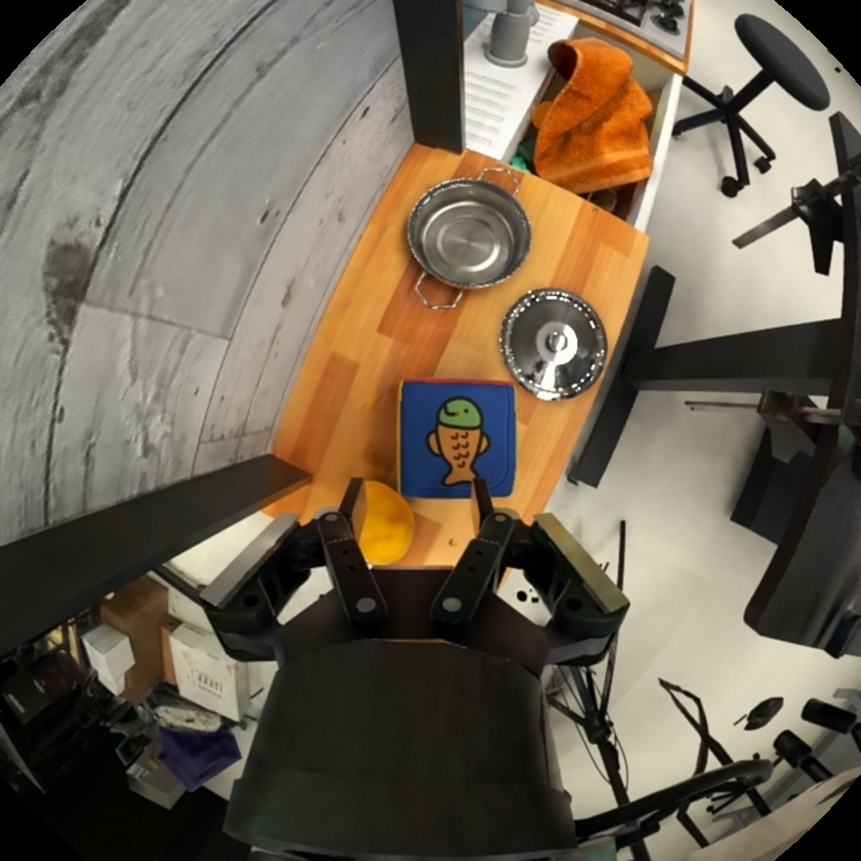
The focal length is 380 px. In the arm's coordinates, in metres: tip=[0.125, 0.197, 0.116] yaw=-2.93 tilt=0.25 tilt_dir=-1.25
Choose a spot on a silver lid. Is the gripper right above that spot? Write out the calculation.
Silver lid: at (536, 339)
Where the gripper would land: (421, 476)
Gap right in the picture ≈ 0.093 m
Gap up in the picture ≈ 0.098 m
Picture right, in the arm's axes = (cos(yaw), sin(yaw)) = (cos(-2.93), sin(-2.93)) = (-0.978, -0.210)
Picture up, in the arm's axes = (-sin(yaw), cos(yaw)) = (0.210, -0.978)
Move = gap right × picture right + gap up × picture up = 0.093 × (-0.978, -0.210) + 0.098 × (0.210, -0.978) = (-0.070, -0.115) m
New position = tip + move = (0.125, 0.197) + (-0.070, -0.115) = (0.055, 0.082) m
Length of the move = √((-0.070)² + (-0.115)²) = 0.135 m
Lined up (within 0.02 m)? 0.135 ≥ 0.02, so no
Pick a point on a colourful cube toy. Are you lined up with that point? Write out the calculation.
Colourful cube toy: at (452, 414)
Where the gripper would land: (421, 476)
Gap right in the picture ≈ 0.020 m
Gap up in the picture ≈ 0.039 m
Picture right, in the arm's axes = (cos(yaw), sin(yaw)) = (cos(-2.93), sin(-2.93)) = (-0.978, -0.210)
Picture up, in the arm's axes = (-sin(yaw), cos(yaw)) = (0.210, -0.978)
Move = gap right × picture right + gap up × picture up = 0.020 × (-0.978, -0.210) + 0.039 × (0.210, -0.978) = (-0.011, -0.042) m
New position = tip + move = (0.125, 0.197) + (-0.011, -0.042) = (0.114, 0.155) m
Length of the move = √((-0.011)² + (-0.042)²) = 0.043 m
Lined up (within 0.02 m)? 0.043 ≥ 0.02, so no
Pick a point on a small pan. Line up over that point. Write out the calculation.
Small pan: at (460, 228)
Where the gripper would land: (421, 476)
Gap right in the picture ≈ 0.030 m
Gap up in the picture ≈ 0.197 m
Picture right, in the arm's axes = (cos(yaw), sin(yaw)) = (cos(-2.93), sin(-2.93)) = (-0.978, -0.210)
Picture up, in the arm's axes = (-sin(yaw), cos(yaw)) = (0.210, -0.978)
Move = gap right × picture right + gap up × picture up = 0.030 × (-0.978, -0.210) + 0.197 × (0.210, -0.978) = (0.012, -0.199) m
New position = tip + move = (0.125, 0.197) + (0.012, -0.199) = (0.137, -0.002) m
Length of the move = √(0.012² + (-0.199)²) = 0.199 m
Lined up before moving (within 0.02 m)? 0.199 ≥ 0.02, so no
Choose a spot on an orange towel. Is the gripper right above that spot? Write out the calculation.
Orange towel: at (604, 133)
Where the gripper would land: (421, 476)
Gap right in the picture ≈ 0.186 m
Gap up in the picture ≈ 0.330 m
Picture right, in the arm's axes = (cos(yaw), sin(yaw)) = (cos(-2.93), sin(-2.93)) = (-0.978, -0.210)
Picture up, in the arm's axes = (-sin(yaw), cos(yaw)) = (0.210, -0.978)
Move = gap right × picture right + gap up × picture up = 0.186 × (-0.978, -0.210) + 0.330 × (0.210, -0.978) = (-0.113, -0.362) m
New position = tip + move = (0.125, 0.197) + (-0.113, -0.362) = (0.012, -0.165) m
Length of the move = √((-0.113)² + (-0.362)²) = 0.379 m
Lined up (within 0.02 m)? 0.379 ≥ 0.02, so no
